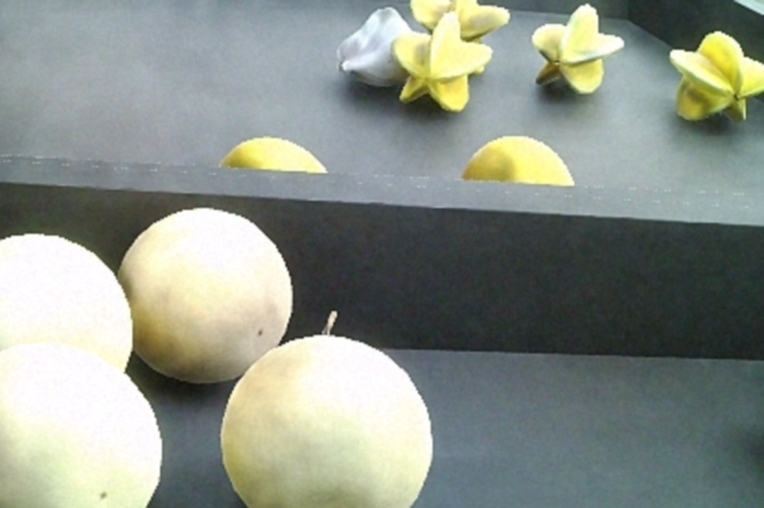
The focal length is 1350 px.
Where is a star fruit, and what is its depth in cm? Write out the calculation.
Position in the image: (435, 57)
Edge pixels: (405, 33), (467, 95)
Size in pixels = √((467 - 405)² + (95 - 33)²) = 88 px
Real size ≈ 6.7 cm
Depth = focal length · real size / size in pixels = 1350 · 6.7 / 88 = 102.8 cm
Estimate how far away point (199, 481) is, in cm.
50.7
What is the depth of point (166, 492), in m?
0.497
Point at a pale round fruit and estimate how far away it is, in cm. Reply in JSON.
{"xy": [15, 446], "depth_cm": 40.8}
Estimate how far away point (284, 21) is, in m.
1.220
